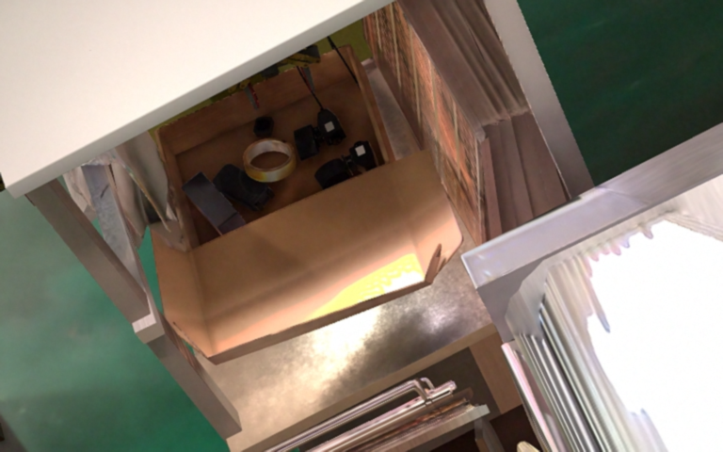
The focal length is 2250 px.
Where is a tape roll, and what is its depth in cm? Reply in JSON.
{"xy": [273, 176], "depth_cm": 373.7}
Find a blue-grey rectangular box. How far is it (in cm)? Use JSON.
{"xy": [214, 201], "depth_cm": 373.2}
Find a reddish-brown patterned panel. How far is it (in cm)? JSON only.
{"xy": [454, 151], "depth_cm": 350.1}
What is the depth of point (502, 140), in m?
3.359
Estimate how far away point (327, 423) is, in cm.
318.5
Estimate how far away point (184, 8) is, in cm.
294.1
